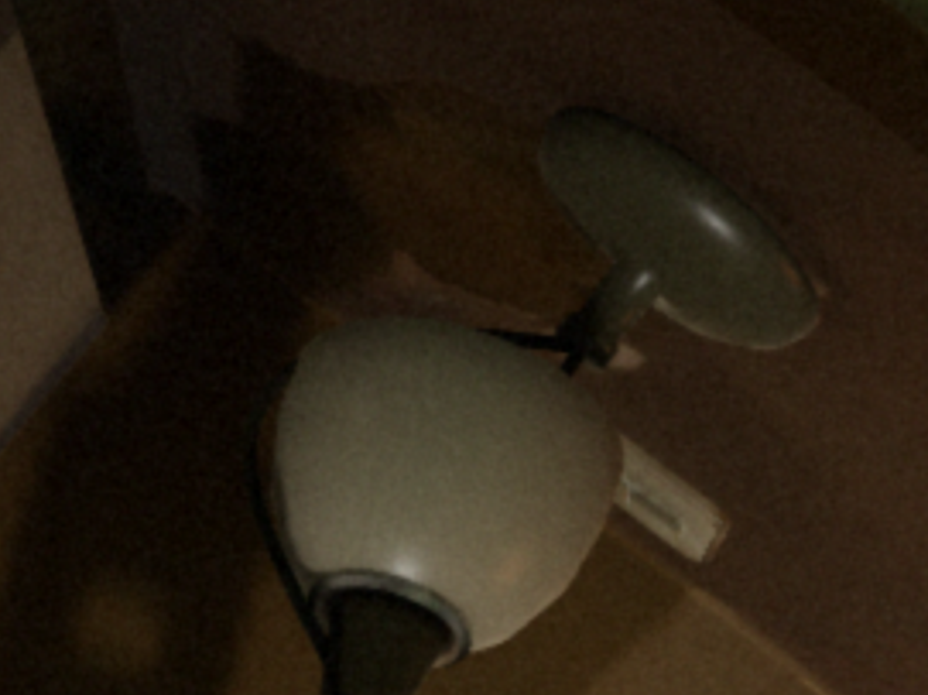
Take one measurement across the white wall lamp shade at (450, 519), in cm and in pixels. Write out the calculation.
Actual span ≈ 11.5 cm
Opposite edges: (274, 570), (622, 471)
Span in the image = √((622 - 274)² + (570 - 471)²) = 362 px
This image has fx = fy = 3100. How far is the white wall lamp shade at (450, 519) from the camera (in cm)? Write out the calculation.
Distance from the camera = focal length · actual span / span in the image = 3100 · 11.5 / 362 = 98.5 cm
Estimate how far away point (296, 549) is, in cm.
96.8
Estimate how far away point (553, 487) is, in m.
0.954
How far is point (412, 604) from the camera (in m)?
0.947
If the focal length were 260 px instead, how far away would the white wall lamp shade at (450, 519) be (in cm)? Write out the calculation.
Distance from the camera = focal length · actual span / span in the image = 260 · 11.5 / 362 = 8.3 cm
